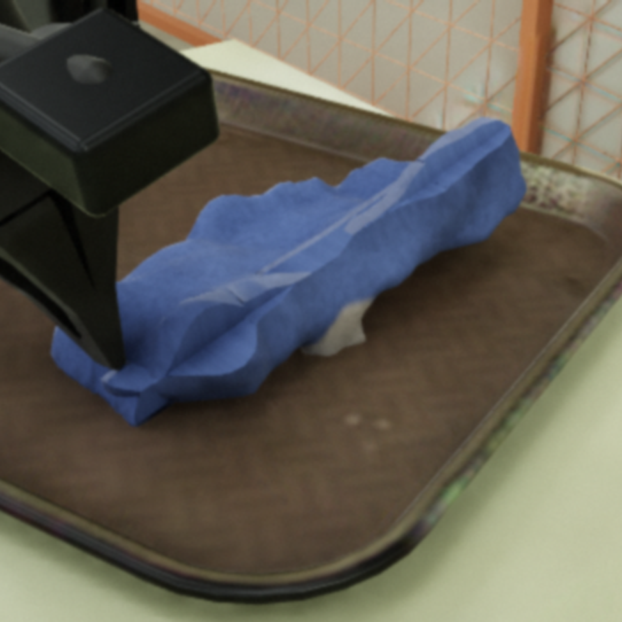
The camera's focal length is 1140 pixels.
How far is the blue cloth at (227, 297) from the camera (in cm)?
45.3
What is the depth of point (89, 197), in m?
0.264
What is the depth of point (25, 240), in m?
0.329
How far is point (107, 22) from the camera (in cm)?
28.3
